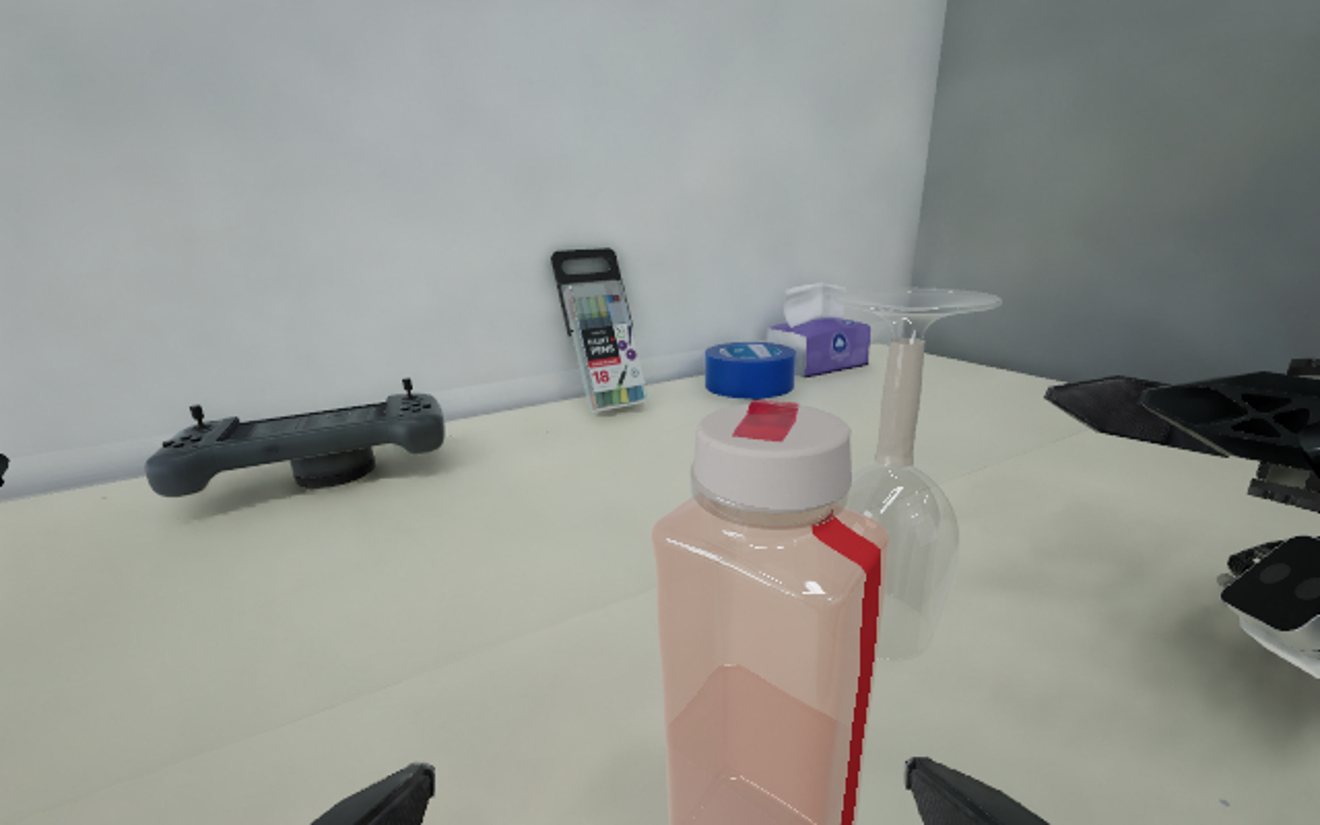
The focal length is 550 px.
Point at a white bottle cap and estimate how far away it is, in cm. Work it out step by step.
Location: (772, 454)
Endpoints: (695, 454), (851, 454)
Span in the image = 851 - 695 = 156 px
Actual span: about 3.7 cm
Distance = focal length * actual span / span in the image = 550 * 3.7 / 156 = 13.0 cm
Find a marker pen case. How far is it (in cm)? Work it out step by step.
Location: (615, 380)
Endpoints: (581, 249), (618, 408)
Span in the image = sqrt((618 - 581)^2 + (408 - 249)^2) = 163 px
Actual span: about 19.9 cm
Distance = focal length * actual span / span in the image = 550 * 19.9 / 163 = 67.1 cm
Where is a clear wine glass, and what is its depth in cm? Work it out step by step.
Location: (910, 590)
Endpoints: (916, 288), (916, 657)
Span in the image = 657 - 288 = 369 px
Actual span: about 18.1 cm
Distance = focal length * actual span / span in the image = 550 * 18.1 / 369 = 27.0 cm
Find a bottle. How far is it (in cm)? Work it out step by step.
Location: (747, 650)
Endpoints: (658, 644), (878, 644)
Span in the image = 878 - 658 = 220 px
Actual span: about 6.0 cm
Distance = focal length * actual span / span in the image = 550 * 6.0 / 220 = 15.0 cm
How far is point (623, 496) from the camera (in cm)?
45.6
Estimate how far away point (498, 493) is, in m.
0.467
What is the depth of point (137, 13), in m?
0.448
